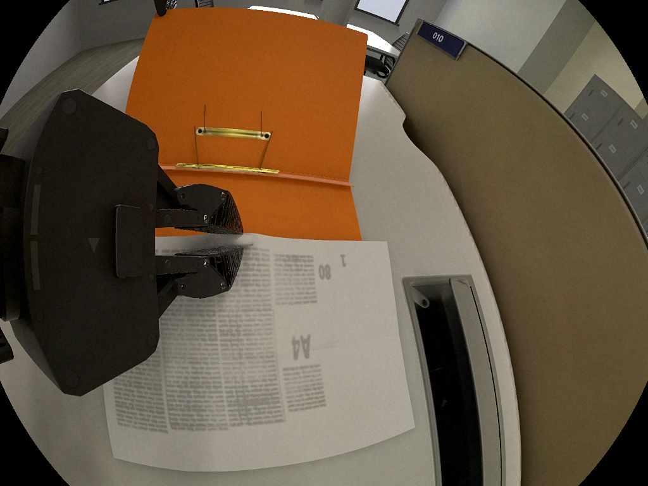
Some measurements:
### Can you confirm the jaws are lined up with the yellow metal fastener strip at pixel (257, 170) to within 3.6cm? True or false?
False.

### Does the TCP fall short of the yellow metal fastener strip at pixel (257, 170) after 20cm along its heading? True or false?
False.

